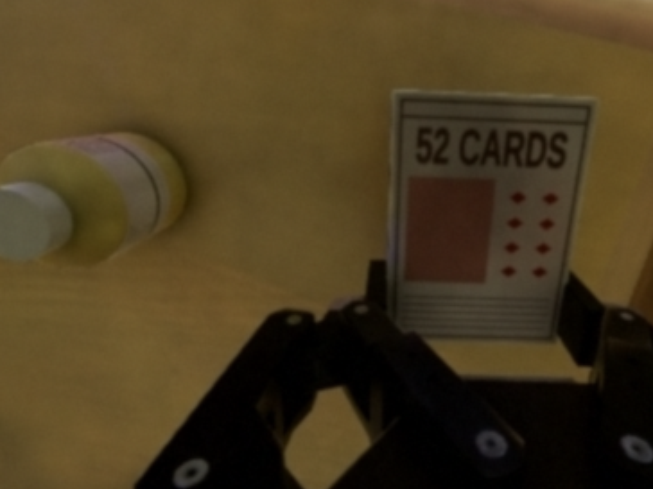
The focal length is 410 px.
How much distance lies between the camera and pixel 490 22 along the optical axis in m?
0.178

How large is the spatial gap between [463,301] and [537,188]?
0.156 feet

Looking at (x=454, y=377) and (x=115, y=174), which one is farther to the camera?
(x=115, y=174)

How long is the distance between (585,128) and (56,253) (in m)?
0.209

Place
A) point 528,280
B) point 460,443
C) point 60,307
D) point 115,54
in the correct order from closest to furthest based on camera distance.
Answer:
1. point 460,443
2. point 528,280
3. point 115,54
4. point 60,307

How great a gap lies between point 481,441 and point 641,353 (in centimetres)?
5.1

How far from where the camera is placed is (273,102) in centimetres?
21.3

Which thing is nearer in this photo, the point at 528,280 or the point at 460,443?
the point at 460,443

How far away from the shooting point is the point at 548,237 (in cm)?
12.7

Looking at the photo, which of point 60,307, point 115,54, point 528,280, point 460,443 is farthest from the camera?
point 60,307

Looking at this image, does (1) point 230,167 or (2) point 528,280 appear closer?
(2) point 528,280

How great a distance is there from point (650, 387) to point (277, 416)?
0.082 m

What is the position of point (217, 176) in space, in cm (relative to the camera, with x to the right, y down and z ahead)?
(-5.2, -3.8, 23.3)

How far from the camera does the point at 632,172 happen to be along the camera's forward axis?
0.187 m

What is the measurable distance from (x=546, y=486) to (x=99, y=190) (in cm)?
18.4

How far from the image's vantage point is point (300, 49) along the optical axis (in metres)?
0.201

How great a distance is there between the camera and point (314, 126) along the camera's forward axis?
21.3 cm

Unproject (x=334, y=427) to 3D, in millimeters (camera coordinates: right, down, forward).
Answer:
(12, 118, 280)

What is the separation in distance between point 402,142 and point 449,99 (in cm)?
2.0

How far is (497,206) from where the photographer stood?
12.7 cm

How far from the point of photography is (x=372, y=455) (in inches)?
2.98

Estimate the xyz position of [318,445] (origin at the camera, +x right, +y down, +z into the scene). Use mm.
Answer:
(2, 132, 287)

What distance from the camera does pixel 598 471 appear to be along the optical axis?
0.066m
